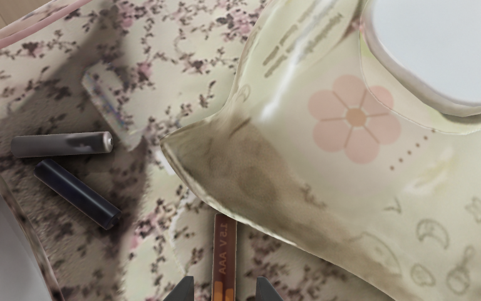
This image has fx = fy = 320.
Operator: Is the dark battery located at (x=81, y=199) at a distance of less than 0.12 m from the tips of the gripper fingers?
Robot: yes
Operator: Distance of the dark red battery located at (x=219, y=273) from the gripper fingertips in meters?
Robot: 0.028 m
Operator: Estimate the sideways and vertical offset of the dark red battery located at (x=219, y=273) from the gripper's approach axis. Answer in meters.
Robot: left by 0.003 m / down by 0.013 m
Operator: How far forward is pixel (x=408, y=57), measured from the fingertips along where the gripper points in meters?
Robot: 0.025 m
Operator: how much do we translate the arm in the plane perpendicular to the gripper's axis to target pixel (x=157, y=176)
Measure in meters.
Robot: left by 0.034 m / up by 0.019 m
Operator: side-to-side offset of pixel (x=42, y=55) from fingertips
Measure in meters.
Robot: left by 0.098 m
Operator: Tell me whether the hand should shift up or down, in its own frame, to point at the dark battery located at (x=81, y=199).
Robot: up
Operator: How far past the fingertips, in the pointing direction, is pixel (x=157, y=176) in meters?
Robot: 0.056 m
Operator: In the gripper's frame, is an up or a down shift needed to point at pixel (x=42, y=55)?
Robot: up
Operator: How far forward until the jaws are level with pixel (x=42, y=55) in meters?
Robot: 0.091 m
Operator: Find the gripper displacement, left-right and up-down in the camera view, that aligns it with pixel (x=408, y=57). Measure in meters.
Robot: right by 0.064 m / up by 0.076 m
